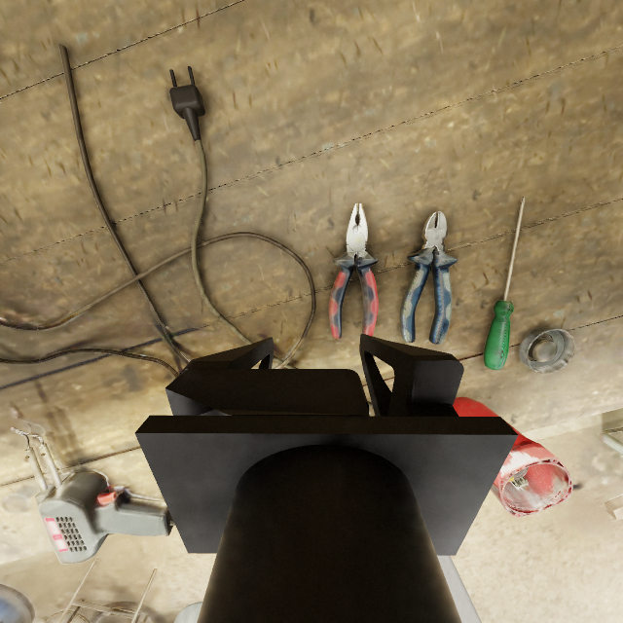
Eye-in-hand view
Could you figure out which of the grey soldering gun at 97,515 and the blue grey side cutter pliers at 438,276 is farther away? the grey soldering gun
At what distance from the camera does point 70,550 appear, in inches? Roughly is fine. 12 inches
how far is the blue grey side cutter pliers at 438,276 from the grey soldering gun at 97,515 in real life
Measure in inches. Roughly is fine. 23 inches
What depth would a depth sensor at the camera report for point 137,413, in inches? Roughly is fine. 13 inches
